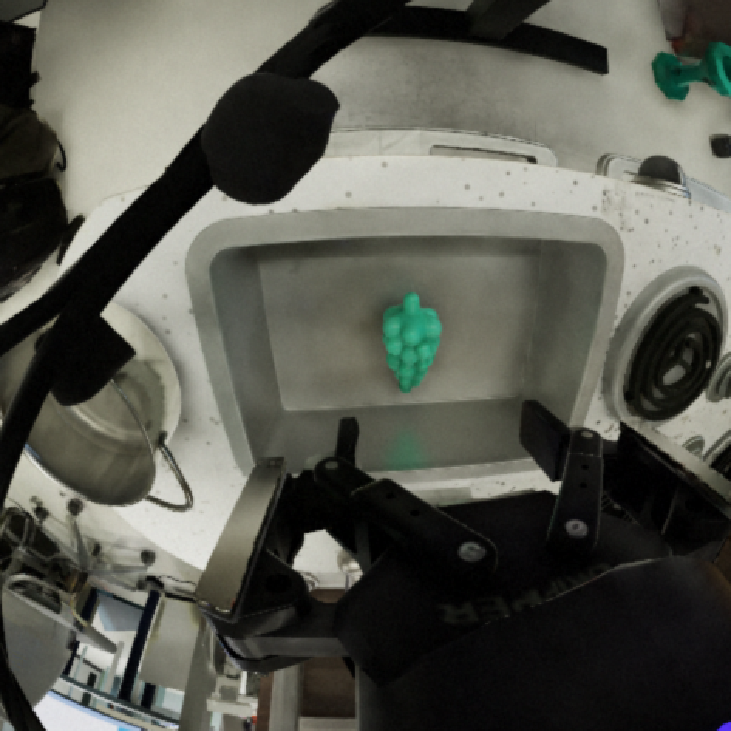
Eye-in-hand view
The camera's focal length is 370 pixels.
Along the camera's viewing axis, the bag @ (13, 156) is 384 millimeters out.
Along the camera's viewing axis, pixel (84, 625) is 898 millimeters out.
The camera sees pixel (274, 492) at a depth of 94 millimeters.
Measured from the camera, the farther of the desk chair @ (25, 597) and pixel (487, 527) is the desk chair @ (25, 597).
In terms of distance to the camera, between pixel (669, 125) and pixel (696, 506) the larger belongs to pixel (669, 125).
